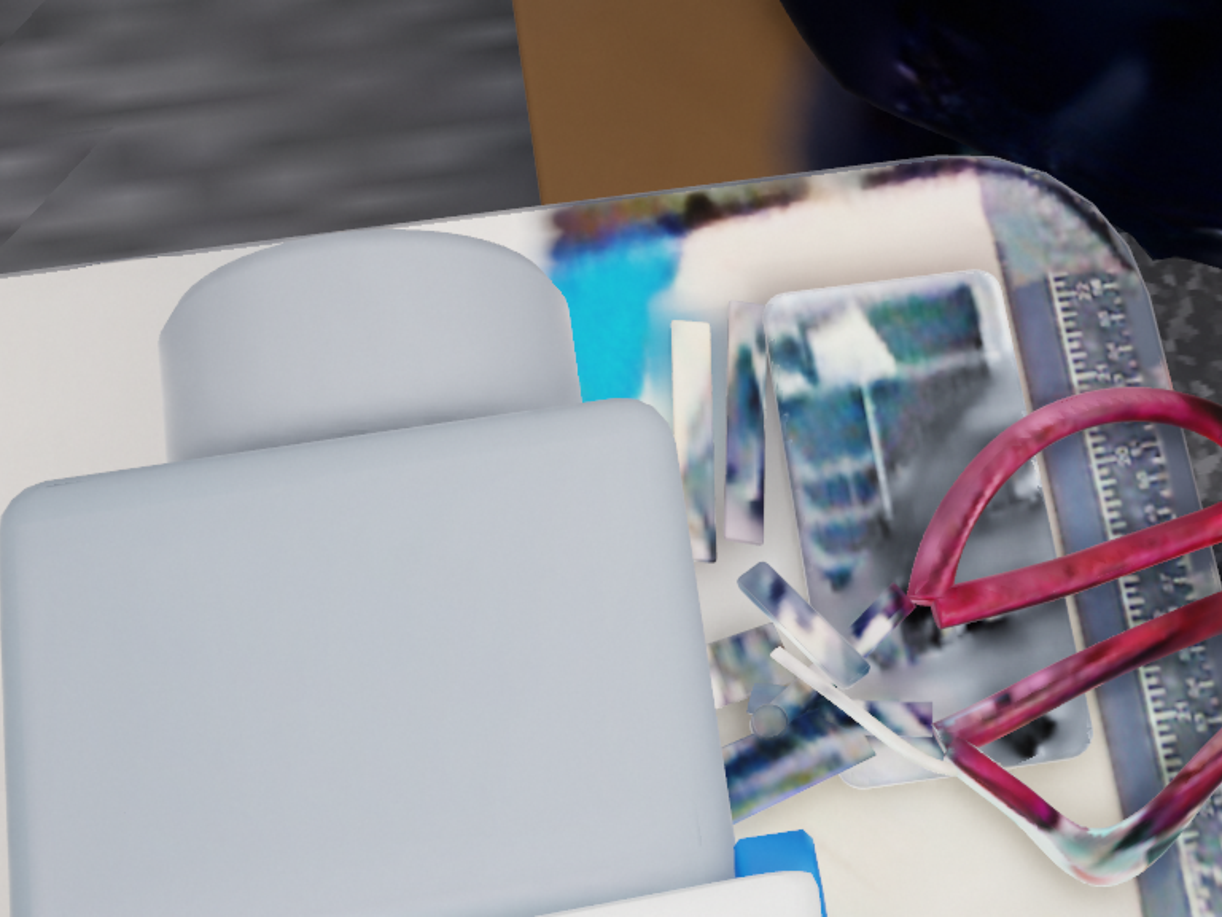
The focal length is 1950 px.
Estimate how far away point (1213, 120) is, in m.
0.969
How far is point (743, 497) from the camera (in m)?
0.557
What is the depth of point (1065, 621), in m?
0.543
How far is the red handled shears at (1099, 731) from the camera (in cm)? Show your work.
Physical size ≈ 6.0 cm
Opposite edges: (1076, 653), (1141, 872)
Size in the image = sqrt((1141 - 1076)^2 + (872 - 653)^2) = 228 px
Depth = focal length * physical size / size in the image = 1950 * 6.0 / 228 = 51.3 cm
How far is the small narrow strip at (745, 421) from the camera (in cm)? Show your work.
Physical size ≈ 7.3 cm
Opposite edges: (743, 542), (747, 302)
Size in the image = sqrt((747 - 743)^2 + (542 - 302)^2) = 240 px
Depth = focal length * physical size / size in the image = 1950 * 7.3 / 240 = 59.3 cm
